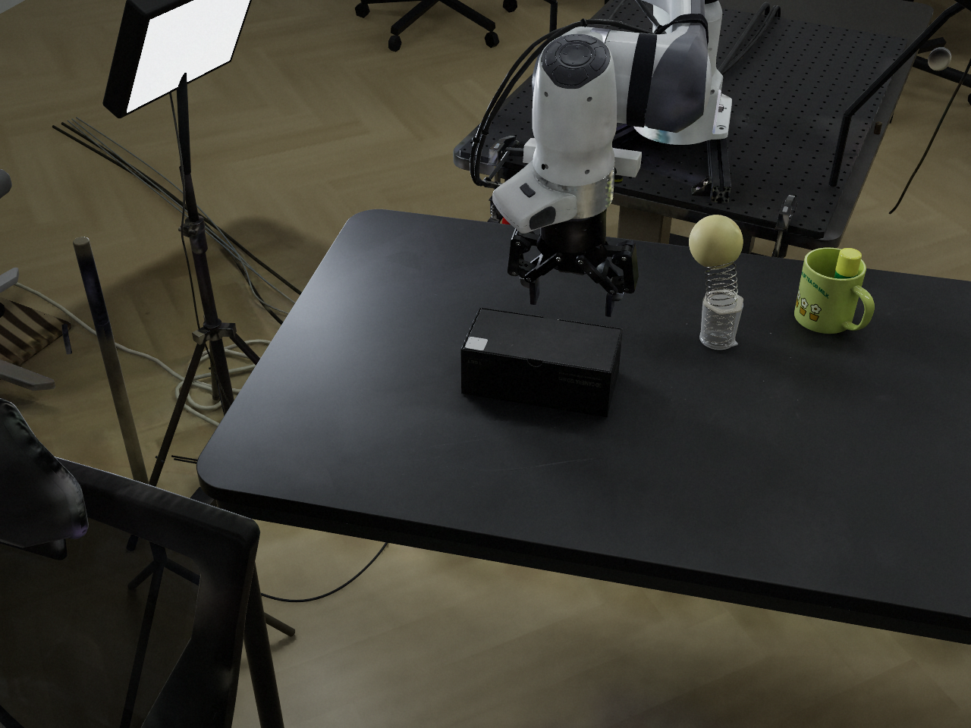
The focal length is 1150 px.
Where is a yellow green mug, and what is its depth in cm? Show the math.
Position in the image: (826, 298)
Endpoints: (799, 285), (873, 299)
Span in the image = √((873 - 799)² + (299 - 285)²) = 75 px
Physical span ≈ 10.6 cm
Distance = focal length × physical span / span in the image = 1150 × 10.6 / 75 = 162.5 cm
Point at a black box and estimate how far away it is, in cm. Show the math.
Position in the image: (547, 344)
Endpoints: (471, 331), (615, 353)
Span in the image = √((615 - 471)² + (353 - 331)²) = 146 px
Physical span ≈ 19.4 cm
Distance = focal length × physical span / span in the image = 1150 × 19.4 / 146 = 152.8 cm
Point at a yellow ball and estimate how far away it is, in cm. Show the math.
Position in the image: (726, 243)
Endpoints: (716, 214), (716, 349)
Span in the image = 349 - 214 = 135 px
Physical span ≈ 19.4 cm
Distance = focal length × physical span / span in the image = 1150 × 19.4 / 135 = 165.3 cm
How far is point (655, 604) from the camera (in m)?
2.204
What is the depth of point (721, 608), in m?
2.197
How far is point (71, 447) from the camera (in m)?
2.550
